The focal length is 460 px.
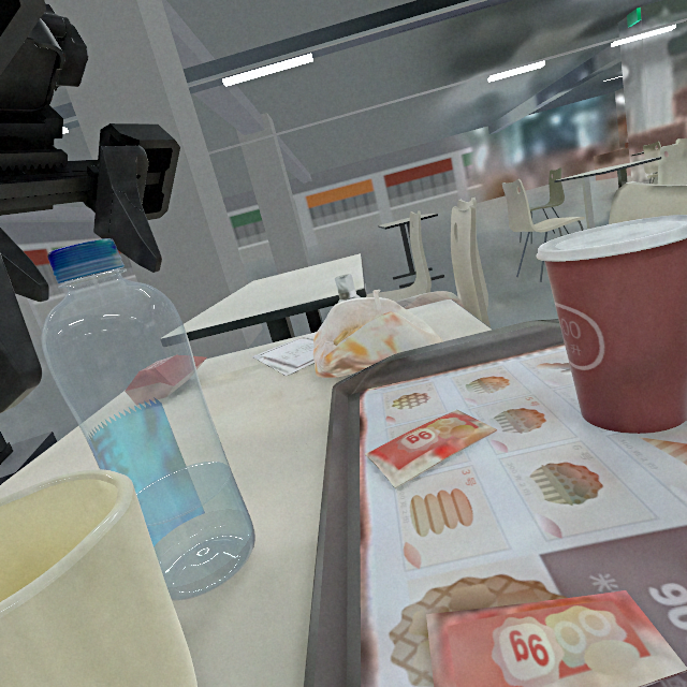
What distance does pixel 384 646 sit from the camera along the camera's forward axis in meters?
0.194

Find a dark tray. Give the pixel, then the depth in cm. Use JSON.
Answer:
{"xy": [342, 472], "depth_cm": 33.2}

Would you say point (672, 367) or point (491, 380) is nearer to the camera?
point (672, 367)

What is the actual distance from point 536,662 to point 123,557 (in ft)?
0.486

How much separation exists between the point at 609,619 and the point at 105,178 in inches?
12.76

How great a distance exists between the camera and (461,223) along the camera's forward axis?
4.982ft

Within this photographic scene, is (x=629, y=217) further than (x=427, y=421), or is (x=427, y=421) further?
(x=629, y=217)

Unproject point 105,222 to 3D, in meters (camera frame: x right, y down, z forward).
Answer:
(-0.145, -0.074, 0.280)

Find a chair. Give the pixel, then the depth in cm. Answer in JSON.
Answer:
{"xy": [472, 294], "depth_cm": 146.4}

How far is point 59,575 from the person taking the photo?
0.421 ft

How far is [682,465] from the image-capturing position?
250 millimetres

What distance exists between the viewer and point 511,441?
31.5 centimetres

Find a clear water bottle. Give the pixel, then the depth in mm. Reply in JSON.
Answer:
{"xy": [120, 366], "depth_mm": 219}

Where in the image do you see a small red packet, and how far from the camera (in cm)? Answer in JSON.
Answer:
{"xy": [438, 443], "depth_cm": 32.5}

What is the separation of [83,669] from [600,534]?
217 mm

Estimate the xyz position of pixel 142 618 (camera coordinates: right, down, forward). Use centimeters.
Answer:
(-6.8, 9.2, 15.4)

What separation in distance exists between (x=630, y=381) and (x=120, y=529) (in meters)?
0.280

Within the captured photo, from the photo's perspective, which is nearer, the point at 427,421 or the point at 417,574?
the point at 417,574

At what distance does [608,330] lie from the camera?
0.271m

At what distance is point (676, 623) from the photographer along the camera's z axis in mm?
171

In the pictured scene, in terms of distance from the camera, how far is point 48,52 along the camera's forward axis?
0.226 m
